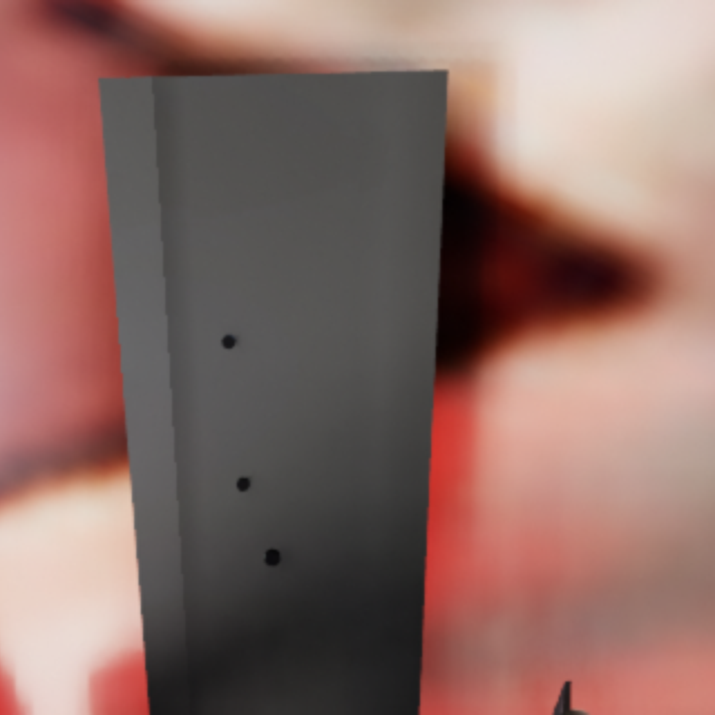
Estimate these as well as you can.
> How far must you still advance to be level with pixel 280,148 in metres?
The remaining forward travel before the fingers are even with pixel 280,148 is 0.008 m.
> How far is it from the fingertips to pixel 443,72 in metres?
Pixel 443,72 is located 0.081 m from the end effector's fingertips.
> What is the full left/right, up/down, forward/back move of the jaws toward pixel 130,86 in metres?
Seen from the gripper's frame, the fingertips reach pixel 130,86 by moving 0.016 m to the left, 0.078 m up and 0.009 m forward.
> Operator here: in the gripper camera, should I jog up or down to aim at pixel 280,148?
For pointing at pixel 280,148, the required shift in the wrist image is up.
